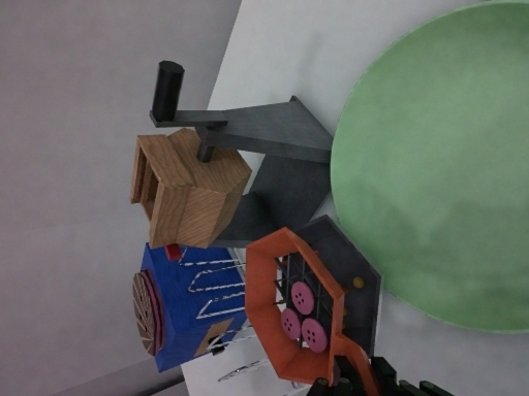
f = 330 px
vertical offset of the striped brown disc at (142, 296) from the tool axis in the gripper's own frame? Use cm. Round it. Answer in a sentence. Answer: The up/down offset of the striped brown disc at (142, 296) from the tool axis, in the gripper's own frame, is 3 cm down.
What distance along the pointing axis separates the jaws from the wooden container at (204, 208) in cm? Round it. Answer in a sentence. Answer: Moving straight along its axis, the tool tip reaches the level of the wooden container after 9 cm.
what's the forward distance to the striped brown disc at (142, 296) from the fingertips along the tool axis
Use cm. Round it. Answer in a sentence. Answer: Only counting the approach direction, the striped brown disc at (142, 296) is forward of the fingertip plane by 29 cm.
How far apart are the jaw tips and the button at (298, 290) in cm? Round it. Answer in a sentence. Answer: The gap from the gripper tips to the button at (298, 290) is around 7 cm.
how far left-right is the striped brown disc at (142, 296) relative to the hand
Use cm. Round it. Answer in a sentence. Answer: Taken left-right from the claw, the striped brown disc at (142, 296) is located 22 cm left.
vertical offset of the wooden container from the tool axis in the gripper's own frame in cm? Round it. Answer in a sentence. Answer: The up/down offset of the wooden container from the tool axis, in the gripper's own frame, is 9 cm up.
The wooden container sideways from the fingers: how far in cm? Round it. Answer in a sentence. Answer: I need to move sideways to line up with the wooden container, and the move is 10 cm left.
